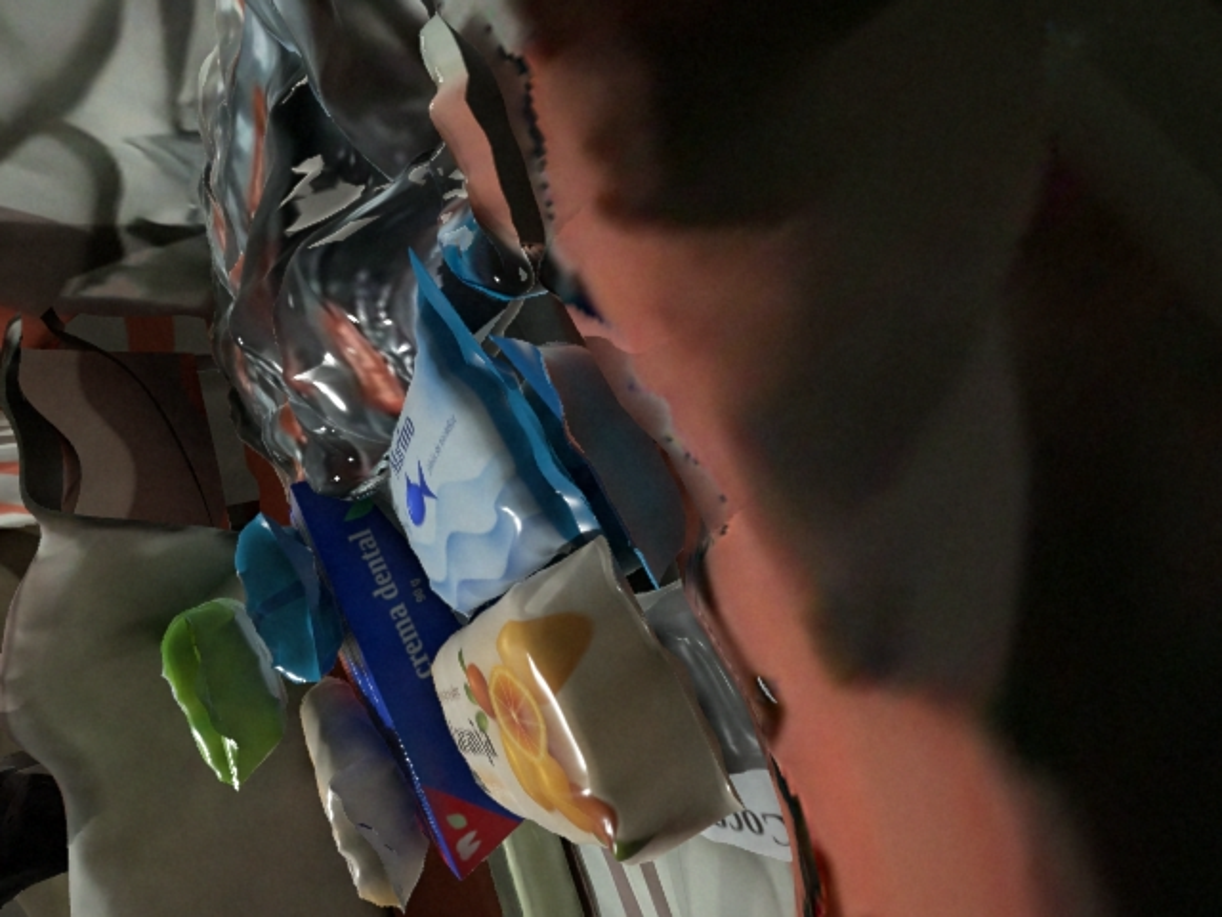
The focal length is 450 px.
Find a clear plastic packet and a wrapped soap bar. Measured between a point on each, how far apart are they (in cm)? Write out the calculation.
Clear plastic packet: at (214, 88), depth ≈ 17.1 cm
Wrapped soap bar: at (264, 575), depth ≈ 15.5 cm
Gap across the image ≈ 18.5 cm
Depth gap = 17.1 - 15.5 = 1.6 cm
Distance = √(gap across the image² + depth gap²) = √(18.5² + 1.6²) = 18.6 cm
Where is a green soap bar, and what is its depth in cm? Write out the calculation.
Position in the image: (207, 686)
Edge pixels: (189, 609), (263, 760)
Apparent size = √((263 - 189)² + (760 - 609)²) = 168 px
Real size ≈ 5.8 cm
Depth = focal length · real size / apparent size = 450 · 5.8 / 168 = 15.5 cm
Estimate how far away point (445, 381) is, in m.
0.103
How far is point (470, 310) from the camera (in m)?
0.107
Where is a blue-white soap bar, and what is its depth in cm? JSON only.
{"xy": [474, 423], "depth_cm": 10.0}
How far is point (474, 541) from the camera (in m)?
0.116
